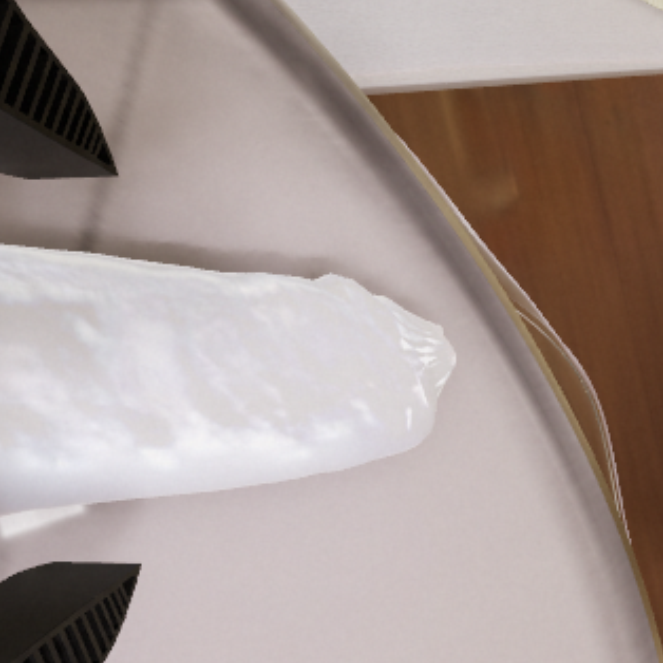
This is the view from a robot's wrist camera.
i need the depth for the surface at [142, 450]
In metres, please. Tell me briefly.
It's about 0.179 meters away.
How far back from the lens is the surface at [229, 294], in metres? Tell me briefly.
0.192 meters from the camera.
What's the distance from my viewpoint to the surface at [74, 583], in metres? Tell me briefly.
Maybe 0.147 meters.
What is the depth value of the surface at [93, 383], in metres? Tell me briefly.
Estimated at 0.177 meters.
Depth difference? the surface at [547, 9] vs. the surface at [1, 271]. In metres, please. Tell me briefly.
Depth difference is 0.245 meters.
In this picture, how far from the camera is the surface at [573, 15], in metres? Tell me briefly.
That's 0.424 meters.
What is the true 3D distance from the surface at [93, 383] to the surface at [1, 271], in metres? Tell me briefly.
That's roughly 0.035 meters.
